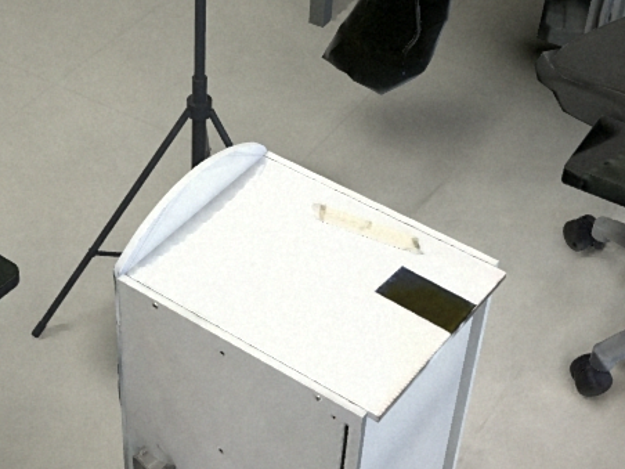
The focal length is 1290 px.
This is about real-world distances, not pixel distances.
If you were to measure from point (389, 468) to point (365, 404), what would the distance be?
20.4 centimetres

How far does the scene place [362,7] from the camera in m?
2.54

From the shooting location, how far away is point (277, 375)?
1209 mm

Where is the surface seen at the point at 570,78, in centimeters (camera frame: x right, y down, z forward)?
(41.9, -25.4, 212.8)

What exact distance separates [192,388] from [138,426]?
141mm

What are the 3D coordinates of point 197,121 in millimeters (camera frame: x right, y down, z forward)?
(-197, -193, 2192)

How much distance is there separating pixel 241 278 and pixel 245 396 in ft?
0.39

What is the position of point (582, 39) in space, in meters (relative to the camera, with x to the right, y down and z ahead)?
(0.449, -0.325, 2.179)

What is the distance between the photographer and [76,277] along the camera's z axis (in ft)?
7.50

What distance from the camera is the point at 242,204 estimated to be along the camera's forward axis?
1374 mm

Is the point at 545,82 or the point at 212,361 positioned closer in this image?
the point at 212,361

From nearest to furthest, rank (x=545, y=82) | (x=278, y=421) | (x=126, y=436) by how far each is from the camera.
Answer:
(x=278, y=421), (x=126, y=436), (x=545, y=82)

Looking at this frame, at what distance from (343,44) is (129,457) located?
4.408 feet

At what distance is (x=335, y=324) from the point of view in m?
1.25

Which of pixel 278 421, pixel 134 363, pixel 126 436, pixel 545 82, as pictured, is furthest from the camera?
pixel 545 82

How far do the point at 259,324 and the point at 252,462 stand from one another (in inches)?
6.43

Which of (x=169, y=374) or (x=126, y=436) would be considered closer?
(x=169, y=374)

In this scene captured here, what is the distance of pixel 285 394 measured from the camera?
1.22 metres

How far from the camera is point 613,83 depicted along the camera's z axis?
210.1cm

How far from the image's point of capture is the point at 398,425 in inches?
52.10

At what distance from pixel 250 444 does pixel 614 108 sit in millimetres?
1070

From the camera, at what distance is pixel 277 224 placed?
4.439 ft
